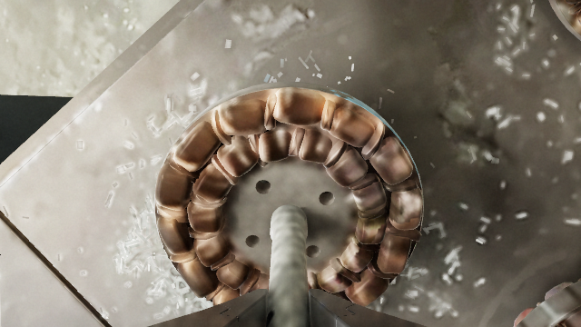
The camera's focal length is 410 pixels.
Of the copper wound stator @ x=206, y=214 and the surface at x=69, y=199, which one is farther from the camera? surface at x=69, y=199
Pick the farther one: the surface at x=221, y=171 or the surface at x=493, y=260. surface at x=493, y=260
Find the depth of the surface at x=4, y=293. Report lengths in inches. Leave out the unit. 10.7
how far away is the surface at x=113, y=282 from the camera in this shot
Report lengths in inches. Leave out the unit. 10.7
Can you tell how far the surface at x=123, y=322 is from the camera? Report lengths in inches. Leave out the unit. 10.8
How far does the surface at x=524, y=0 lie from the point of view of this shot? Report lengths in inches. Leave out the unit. 9.5
